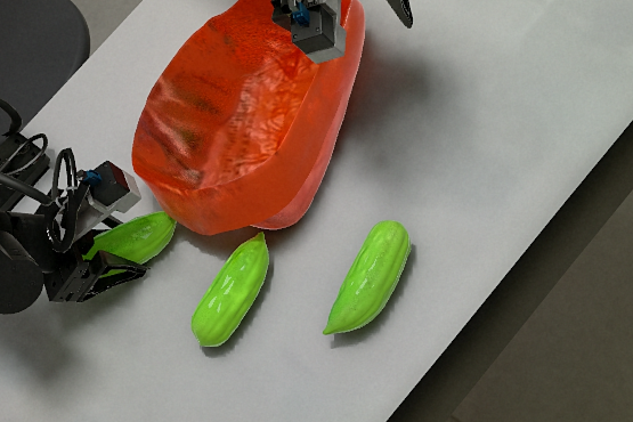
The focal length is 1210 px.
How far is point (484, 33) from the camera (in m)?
1.27
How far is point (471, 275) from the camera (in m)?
1.14
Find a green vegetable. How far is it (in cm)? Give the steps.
Position in the image: (213, 319)
Edge pixels: (199, 343), (265, 240)
Size in the image = sqrt((265 - 199)^2 + (343 - 240)^2) = 122 px
True size ≈ 12.0 cm
Depth = focal length * true size / size in the image = 1210 * 12.0 / 122 = 119.0 cm
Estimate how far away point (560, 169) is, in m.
1.16
